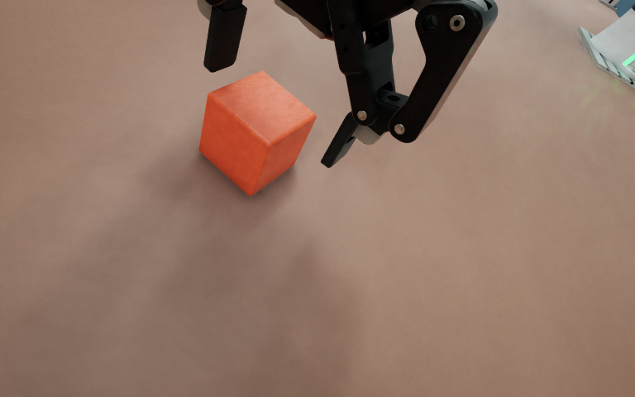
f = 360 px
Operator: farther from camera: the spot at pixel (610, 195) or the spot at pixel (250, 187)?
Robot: The spot at pixel (610, 195)
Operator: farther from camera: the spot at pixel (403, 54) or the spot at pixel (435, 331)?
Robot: The spot at pixel (403, 54)
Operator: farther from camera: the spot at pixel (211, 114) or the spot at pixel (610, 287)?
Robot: The spot at pixel (610, 287)
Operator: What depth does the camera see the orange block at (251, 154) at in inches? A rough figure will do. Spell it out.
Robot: Nine inches
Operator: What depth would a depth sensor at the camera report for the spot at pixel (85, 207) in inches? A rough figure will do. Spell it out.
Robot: Eight inches
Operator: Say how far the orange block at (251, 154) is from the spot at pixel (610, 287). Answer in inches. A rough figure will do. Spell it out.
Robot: Fourteen inches
